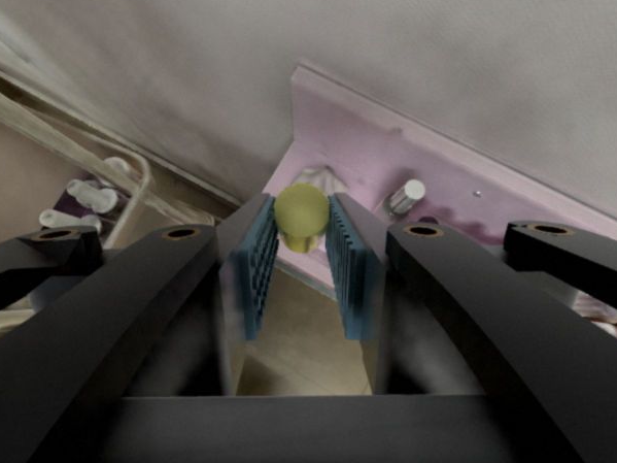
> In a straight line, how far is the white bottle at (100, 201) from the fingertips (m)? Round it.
0.32m
